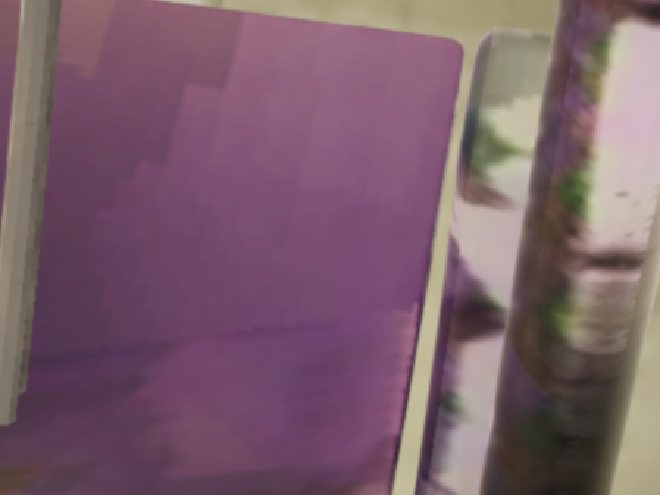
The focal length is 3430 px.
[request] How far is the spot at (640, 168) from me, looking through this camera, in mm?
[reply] 843 mm.
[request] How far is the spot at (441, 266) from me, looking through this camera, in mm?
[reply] 2117 mm.
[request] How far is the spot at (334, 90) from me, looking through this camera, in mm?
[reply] 1164 mm.
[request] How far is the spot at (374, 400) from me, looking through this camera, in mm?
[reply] 1087 mm.
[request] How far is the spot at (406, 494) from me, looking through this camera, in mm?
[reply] 2014 mm.
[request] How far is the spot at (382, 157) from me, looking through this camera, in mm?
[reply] 1147 mm.
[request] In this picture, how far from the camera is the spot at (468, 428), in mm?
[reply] 1051 mm.
